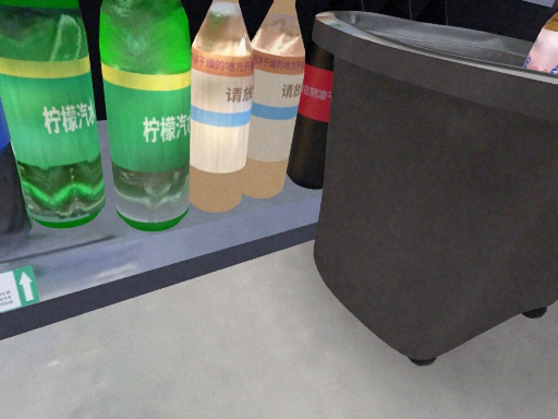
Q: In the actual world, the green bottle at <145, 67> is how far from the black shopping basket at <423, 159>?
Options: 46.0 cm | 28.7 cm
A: 28.7 cm
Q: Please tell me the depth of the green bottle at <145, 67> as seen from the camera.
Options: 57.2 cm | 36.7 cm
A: 36.7 cm
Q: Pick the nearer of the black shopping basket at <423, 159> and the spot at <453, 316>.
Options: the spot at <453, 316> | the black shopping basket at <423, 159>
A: the black shopping basket at <423, 159>
